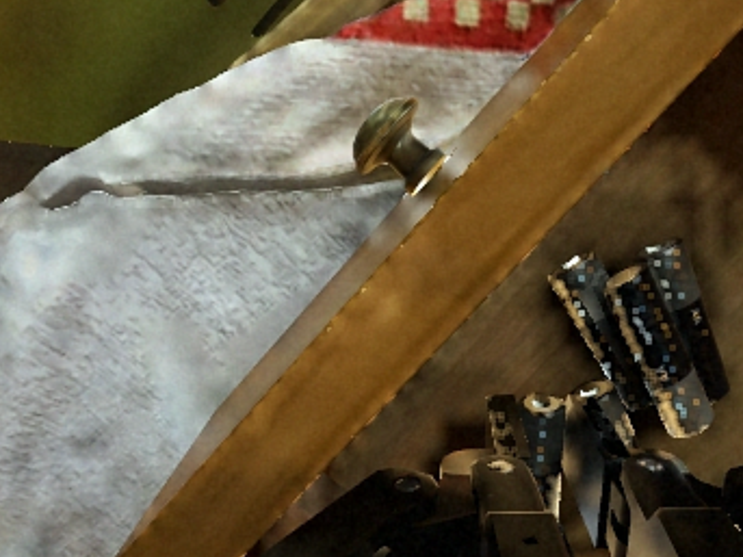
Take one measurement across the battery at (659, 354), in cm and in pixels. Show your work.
Physical span ≈ 4.9 cm
Opposite edges: (621, 271), (697, 433)
Span in the image = sqrt((697 - 621)^2 + (433 - 271)^2) = 179 px
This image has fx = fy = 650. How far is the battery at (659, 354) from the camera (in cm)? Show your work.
Depth = focal length * physical span / span in the image = 650 * 4.9 / 179 = 17.8 cm
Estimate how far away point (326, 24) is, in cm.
18.3
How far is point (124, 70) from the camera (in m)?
0.297
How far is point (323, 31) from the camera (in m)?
0.183
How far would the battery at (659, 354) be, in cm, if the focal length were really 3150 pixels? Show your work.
Depth = focal length * physical span / span in the image = 3150 * 4.9 / 179 = 86.2 cm
